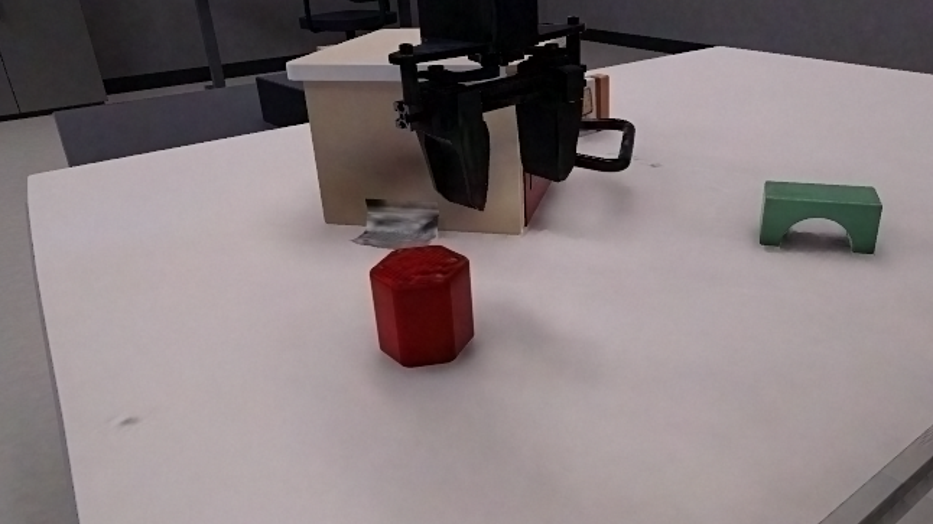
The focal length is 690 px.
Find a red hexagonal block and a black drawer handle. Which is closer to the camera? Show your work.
Red hexagonal block: pixel (436, 318), depth ~ 29.2 cm
Black drawer handle: pixel (626, 160), depth ~ 41.9 cm
Comparison: 29.2 < 41.9
Closer to the camera: red hexagonal block
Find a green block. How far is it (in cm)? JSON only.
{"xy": [855, 212], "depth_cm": 37.9}
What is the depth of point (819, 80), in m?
0.80
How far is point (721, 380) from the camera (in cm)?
28.6
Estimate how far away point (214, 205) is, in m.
0.50
